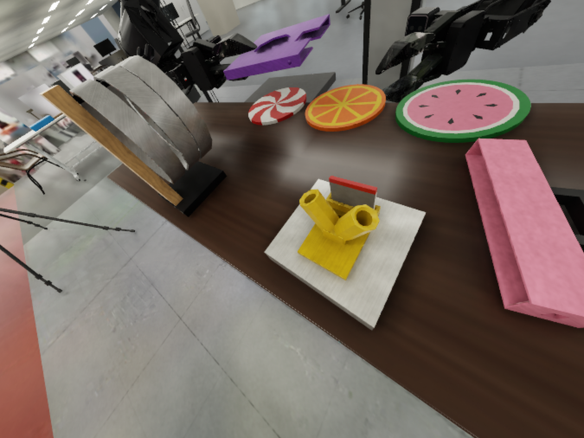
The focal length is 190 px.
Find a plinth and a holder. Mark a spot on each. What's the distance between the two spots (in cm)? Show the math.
Plinth: at (394, 232), depth ≈ 17.3 cm
Holder: at (341, 228), depth ≈ 15.8 cm
Difference in the image plane ≈ 5.4 cm
Depth difference = 17.3 − 15.8 = 1.5 cm
Total distance = √(difference in the image plane² + depth difference²) = √(5.4² + 1.5²) = 5.6 cm
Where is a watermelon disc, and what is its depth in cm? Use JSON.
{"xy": [465, 115], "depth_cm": 24.2}
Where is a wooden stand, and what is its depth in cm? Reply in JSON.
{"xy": [183, 188], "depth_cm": 33.4}
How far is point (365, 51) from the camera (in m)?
0.664
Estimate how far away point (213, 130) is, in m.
0.465
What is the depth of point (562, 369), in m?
0.117
